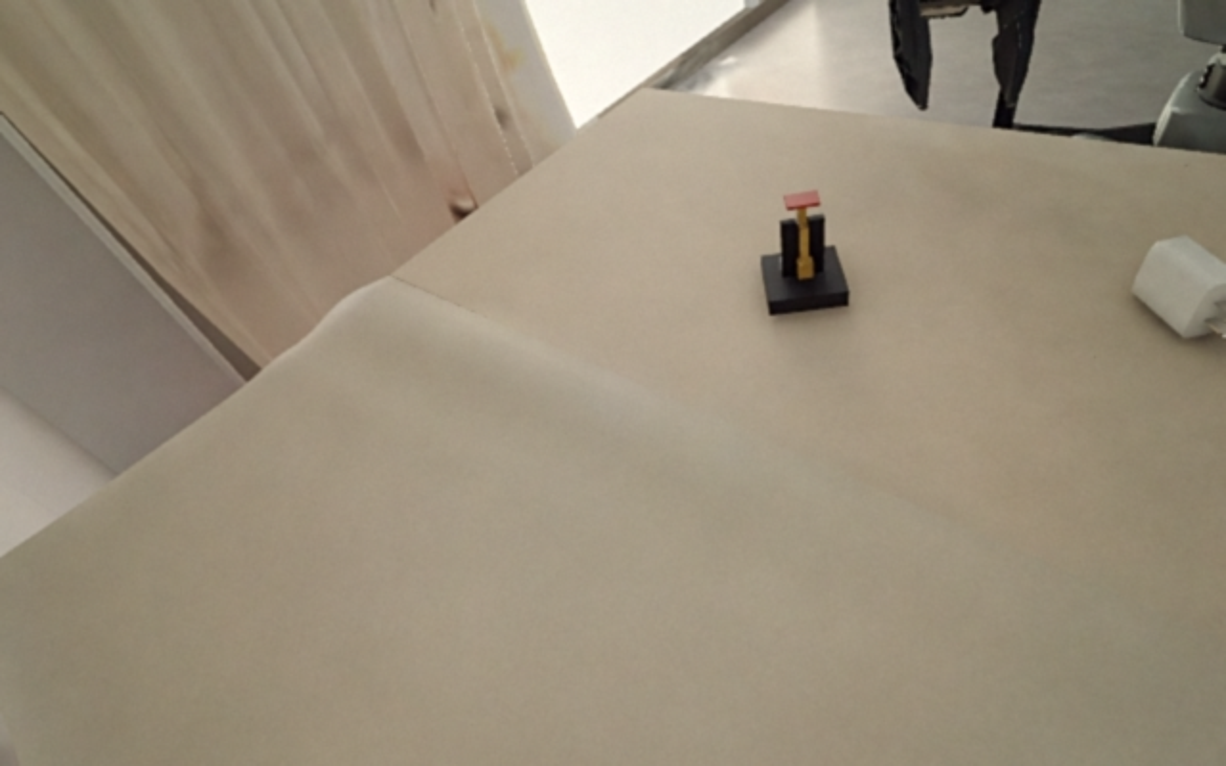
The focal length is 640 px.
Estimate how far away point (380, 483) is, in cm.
44.5
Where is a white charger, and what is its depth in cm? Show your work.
Location: (1194, 301)
Endpoints: (1179, 237), (1179, 332)
Size in pixels = 332 - 237 = 95 px
True size ≈ 5.6 cm
Distance from the camera = focal length × true size / size in pixels = 640 × 5.6 / 95 = 37.7 cm
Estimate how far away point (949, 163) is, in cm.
55.2
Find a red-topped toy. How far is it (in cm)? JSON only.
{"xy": [807, 265], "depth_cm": 45.0}
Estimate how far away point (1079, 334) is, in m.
0.400
